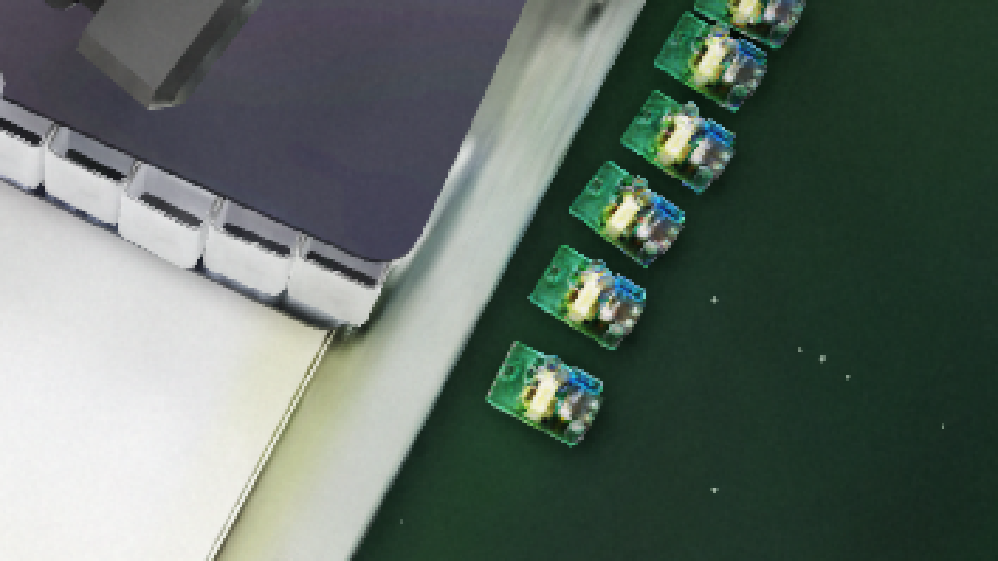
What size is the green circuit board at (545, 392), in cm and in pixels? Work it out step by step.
Physical span ≈ 4.4 cm
Opposite edges: (501, 369), (594, 417)
Span in pixels = √((594 - 501)² + (417 - 369)²) = 105 px
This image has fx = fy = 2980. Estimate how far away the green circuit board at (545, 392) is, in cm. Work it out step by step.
Depth = focal length × physical span / span in pixels = 2980 × 4.4 / 105 = 124.9 cm
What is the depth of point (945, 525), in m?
1.26
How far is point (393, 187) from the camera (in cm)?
121.6
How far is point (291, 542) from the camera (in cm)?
121.9
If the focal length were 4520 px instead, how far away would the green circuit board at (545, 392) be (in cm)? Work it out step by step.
Depth = focal length × physical span / span in pixels = 4520 × 4.4 / 105 = 189.4 cm
